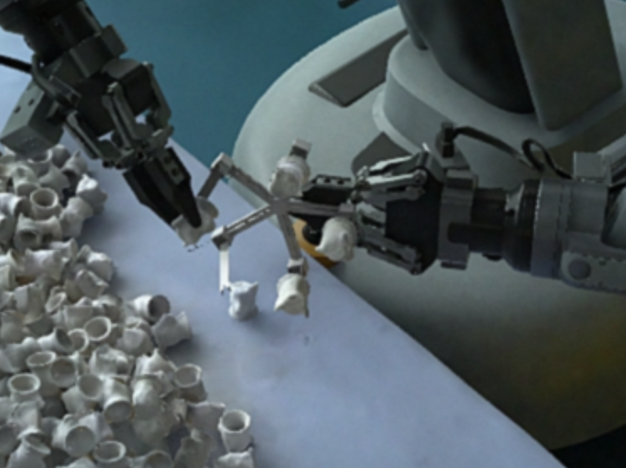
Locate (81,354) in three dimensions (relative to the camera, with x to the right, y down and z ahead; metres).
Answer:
(-0.186, 0.097, 1.472)

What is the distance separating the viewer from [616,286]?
129.5cm

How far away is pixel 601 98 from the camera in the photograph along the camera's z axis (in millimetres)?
1879

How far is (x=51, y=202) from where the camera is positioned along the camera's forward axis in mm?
1645

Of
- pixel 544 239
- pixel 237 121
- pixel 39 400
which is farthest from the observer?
pixel 237 121

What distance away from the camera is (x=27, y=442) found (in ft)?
4.563

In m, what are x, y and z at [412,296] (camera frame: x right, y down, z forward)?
(0.098, 0.061, 1.806)

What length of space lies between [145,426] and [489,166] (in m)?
0.582

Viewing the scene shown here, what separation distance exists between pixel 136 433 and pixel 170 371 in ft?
0.234

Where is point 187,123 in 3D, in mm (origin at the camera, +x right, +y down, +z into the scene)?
(-166, -146, 2417)

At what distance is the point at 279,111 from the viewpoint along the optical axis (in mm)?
2012

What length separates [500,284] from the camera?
71.16 inches

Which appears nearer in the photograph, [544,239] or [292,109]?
[544,239]

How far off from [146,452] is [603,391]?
59.2cm

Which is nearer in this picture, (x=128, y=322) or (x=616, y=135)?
(x=128, y=322)

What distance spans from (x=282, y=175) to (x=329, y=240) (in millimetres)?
59

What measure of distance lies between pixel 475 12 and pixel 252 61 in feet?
2.716

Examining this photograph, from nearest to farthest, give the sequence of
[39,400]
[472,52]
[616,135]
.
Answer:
1. [39,400]
2. [472,52]
3. [616,135]

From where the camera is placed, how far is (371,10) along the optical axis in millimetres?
2588

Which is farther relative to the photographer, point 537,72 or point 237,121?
point 237,121

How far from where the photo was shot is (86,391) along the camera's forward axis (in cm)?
144.0

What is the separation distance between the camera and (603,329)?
5.930ft

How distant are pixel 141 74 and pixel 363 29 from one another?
0.887 m
